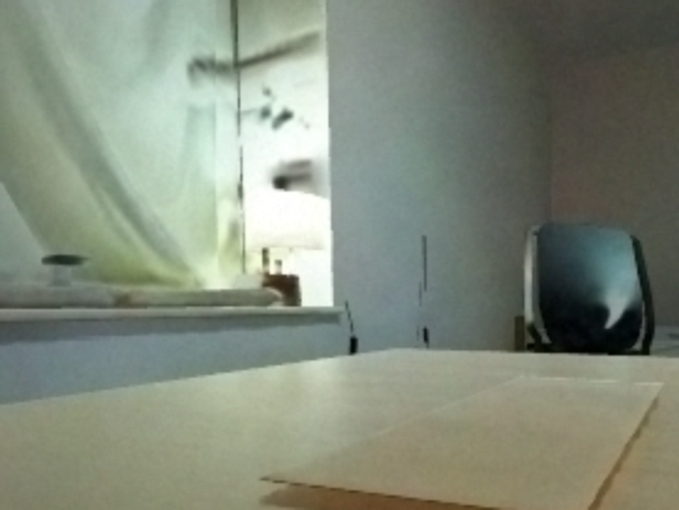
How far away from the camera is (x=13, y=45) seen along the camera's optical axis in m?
1.510

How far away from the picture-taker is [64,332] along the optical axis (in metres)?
1.116

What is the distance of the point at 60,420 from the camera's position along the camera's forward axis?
112 millimetres

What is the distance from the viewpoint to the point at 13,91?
1.493 m

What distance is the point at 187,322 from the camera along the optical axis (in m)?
1.337

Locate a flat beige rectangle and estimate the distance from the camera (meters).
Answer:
(481, 435), 0.071 meters

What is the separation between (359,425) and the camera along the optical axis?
0.308 ft

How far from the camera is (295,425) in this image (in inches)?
3.80

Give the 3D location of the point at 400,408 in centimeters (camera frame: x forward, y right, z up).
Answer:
(10.9, 1.5, -3.4)

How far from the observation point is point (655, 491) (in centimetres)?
5.1

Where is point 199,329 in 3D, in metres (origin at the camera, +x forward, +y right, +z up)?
(1.362, -0.318, -0.206)
